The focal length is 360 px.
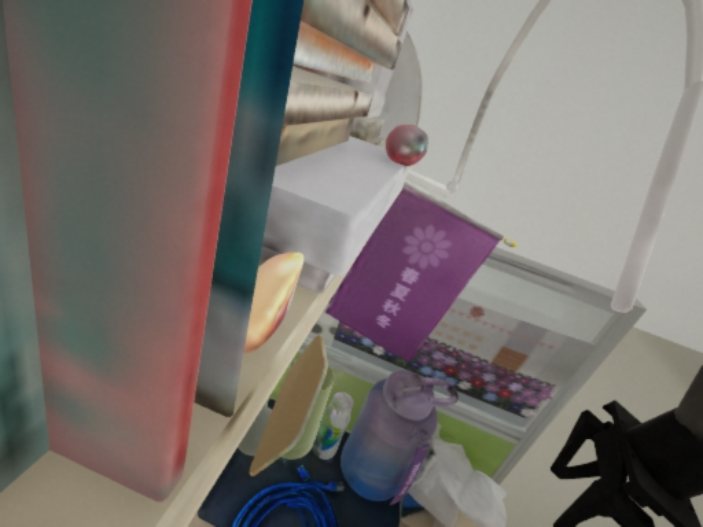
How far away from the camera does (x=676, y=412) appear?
0.952 ft

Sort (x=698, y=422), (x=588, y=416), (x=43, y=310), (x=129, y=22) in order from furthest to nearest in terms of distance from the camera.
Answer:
1. (x=588, y=416)
2. (x=698, y=422)
3. (x=43, y=310)
4. (x=129, y=22)

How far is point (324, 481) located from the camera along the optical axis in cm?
58.8

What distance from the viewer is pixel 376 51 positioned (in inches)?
7.32

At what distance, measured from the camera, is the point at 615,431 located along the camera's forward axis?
0.32 metres

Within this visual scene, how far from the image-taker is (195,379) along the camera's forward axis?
2.74 inches

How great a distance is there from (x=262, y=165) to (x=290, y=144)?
106 millimetres

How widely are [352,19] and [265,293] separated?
0.361 feet

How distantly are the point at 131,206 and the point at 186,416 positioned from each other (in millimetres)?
44

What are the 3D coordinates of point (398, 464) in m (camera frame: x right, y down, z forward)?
(0.070, 0.299, 0.530)

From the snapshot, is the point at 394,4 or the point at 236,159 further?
the point at 394,4

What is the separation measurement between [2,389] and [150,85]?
62mm

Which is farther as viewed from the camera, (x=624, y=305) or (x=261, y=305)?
(x=624, y=305)

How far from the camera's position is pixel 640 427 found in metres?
0.31

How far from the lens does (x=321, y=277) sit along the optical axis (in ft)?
0.52

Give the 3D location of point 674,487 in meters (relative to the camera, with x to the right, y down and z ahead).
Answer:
(0.253, 0.175, 0.279)

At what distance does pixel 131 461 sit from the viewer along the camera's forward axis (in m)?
0.07
